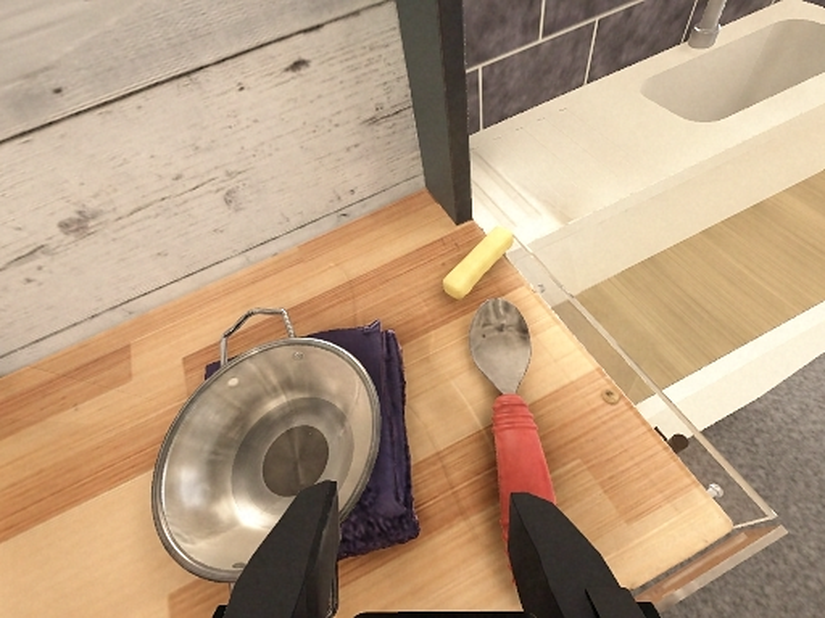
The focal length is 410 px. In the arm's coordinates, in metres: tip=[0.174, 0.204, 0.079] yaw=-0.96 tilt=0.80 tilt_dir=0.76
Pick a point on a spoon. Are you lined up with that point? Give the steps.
Spoon: at (505, 338)
Going straight down, the gripper lands at: (444, 540)
Offset right in the image ≈ 0.037 m
Offset up in the image ≈ 0.093 m
Image right, in the arm's axes = (cos(yaw), sin(yaw)) = (cos(-0.96), sin(-0.96)) = (0.574, -0.819)
Image up, in the arm's axes = (-sin(yaw), cos(yaw)) = (0.819, 0.574)
Move = offset right * image right + offset up * image up = 0.037 * (0.574, -0.819) + 0.093 * (0.819, 0.574) = (0.097, 0.023) m
New position = tip + move = (0.174, 0.204) + (0.097, 0.023) = (0.271, 0.227) m
Length of the move = sqrt(0.097^2 + 0.023^2) = 0.100 m
Lined up (within 0.02 m)? 0.100 >= 0.02, so no
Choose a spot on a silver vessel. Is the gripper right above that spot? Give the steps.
Silver vessel: at (234, 478)
Going straight down, the gripper lands at: (444, 540)
Offset right in the image ≈ -0.096 m
Offset up in the image ≈ 0.025 m
Image right, in the arm's axes = (cos(yaw), sin(yaw)) = (cos(-0.96), sin(-0.96)) = (0.574, -0.819)
Image up, in the arm's axes = (-sin(yaw), cos(yaw)) = (0.819, 0.574)
Move = offset right * image right + offset up * image up = -0.096 * (0.574, -0.819) + 0.025 * (0.819, 0.574) = (-0.035, 0.093) m
New position = tip + move = (0.174, 0.204) + (-0.035, 0.093) = (0.139, 0.297) m
Length of the move = sqrt((-0.035)^2 + 0.093^2) = 0.099 m
Lined up (within 0.02 m)? 0.099 >= 0.02, so no
